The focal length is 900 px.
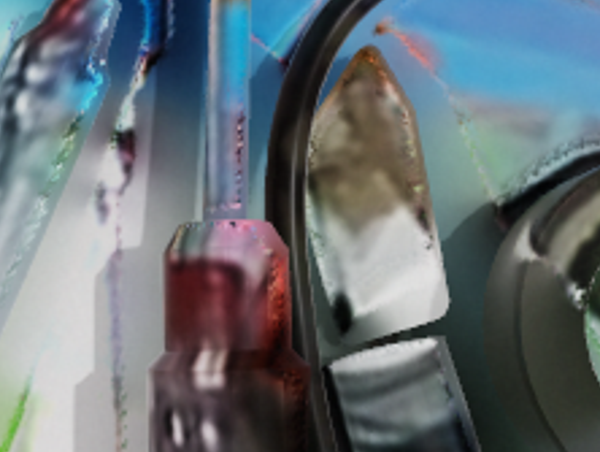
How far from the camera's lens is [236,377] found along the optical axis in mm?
121

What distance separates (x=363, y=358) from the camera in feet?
0.42

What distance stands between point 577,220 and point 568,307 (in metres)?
0.01

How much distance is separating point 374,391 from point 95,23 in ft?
0.22

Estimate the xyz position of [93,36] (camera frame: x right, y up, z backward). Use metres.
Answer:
(-0.032, 0.029, -0.135)

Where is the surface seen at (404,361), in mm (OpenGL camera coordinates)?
(14, -18, -129)

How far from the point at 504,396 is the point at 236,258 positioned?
4.9cm

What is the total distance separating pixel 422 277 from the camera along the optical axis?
147 millimetres

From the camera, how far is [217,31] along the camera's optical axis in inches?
5.39

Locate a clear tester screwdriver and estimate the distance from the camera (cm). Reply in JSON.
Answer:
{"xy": [4, 190], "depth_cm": 12.7}

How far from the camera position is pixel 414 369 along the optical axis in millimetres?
129

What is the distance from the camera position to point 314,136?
146 mm

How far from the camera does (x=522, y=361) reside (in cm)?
13.4

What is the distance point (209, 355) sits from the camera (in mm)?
123

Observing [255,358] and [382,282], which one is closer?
[255,358]
